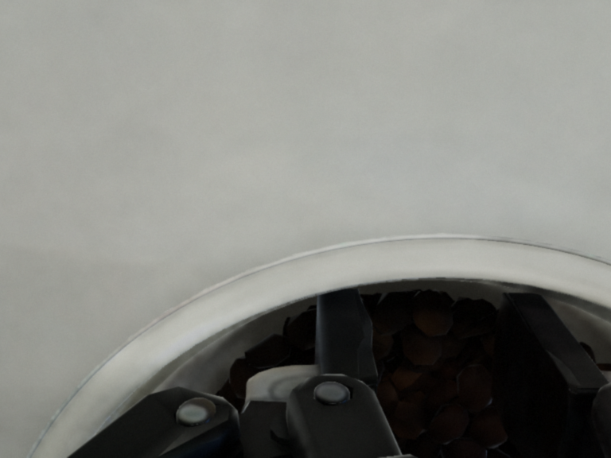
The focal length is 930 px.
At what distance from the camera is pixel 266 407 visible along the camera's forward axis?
0.130 metres

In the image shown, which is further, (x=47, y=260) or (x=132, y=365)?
(x=47, y=260)

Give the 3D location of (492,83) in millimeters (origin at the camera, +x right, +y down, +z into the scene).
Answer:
(38, -30, 193)

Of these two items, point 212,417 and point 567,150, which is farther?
point 567,150

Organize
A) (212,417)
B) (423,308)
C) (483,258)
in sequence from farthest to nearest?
(423,308)
(483,258)
(212,417)

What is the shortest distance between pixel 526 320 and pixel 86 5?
0.105 metres

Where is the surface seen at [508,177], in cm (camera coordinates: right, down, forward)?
(4.3, -1.1, 20.1)

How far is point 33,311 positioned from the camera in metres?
0.208

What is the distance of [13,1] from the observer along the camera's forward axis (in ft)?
0.603

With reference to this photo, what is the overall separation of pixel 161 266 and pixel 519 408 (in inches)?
3.42

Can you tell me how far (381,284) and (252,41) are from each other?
0.059 metres

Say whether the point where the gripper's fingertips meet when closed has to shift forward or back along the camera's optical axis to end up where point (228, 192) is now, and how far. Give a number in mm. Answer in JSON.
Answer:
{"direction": "forward", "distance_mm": 28}

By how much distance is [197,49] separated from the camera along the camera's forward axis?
189 millimetres

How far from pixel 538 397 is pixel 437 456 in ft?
0.161

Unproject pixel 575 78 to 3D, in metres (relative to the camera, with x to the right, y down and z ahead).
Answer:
(0.056, -0.031, 0.193)

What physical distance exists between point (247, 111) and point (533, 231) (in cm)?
6.8

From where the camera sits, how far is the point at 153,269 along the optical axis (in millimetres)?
205

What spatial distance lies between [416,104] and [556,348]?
0.068 metres

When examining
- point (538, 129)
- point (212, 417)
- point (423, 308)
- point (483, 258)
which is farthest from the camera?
point (538, 129)

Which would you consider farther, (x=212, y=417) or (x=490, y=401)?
(x=490, y=401)

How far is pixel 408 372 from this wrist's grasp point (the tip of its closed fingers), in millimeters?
24

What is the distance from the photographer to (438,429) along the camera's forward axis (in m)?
0.186

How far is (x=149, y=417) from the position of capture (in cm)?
11.8

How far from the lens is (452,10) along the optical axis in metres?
0.188

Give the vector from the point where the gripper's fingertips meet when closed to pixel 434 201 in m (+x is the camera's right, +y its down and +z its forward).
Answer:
(0.006, -0.027, 0.030)

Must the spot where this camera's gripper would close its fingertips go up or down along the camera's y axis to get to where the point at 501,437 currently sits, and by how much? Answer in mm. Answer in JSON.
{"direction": "down", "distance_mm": 21}

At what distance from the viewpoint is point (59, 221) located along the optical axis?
0.658 ft
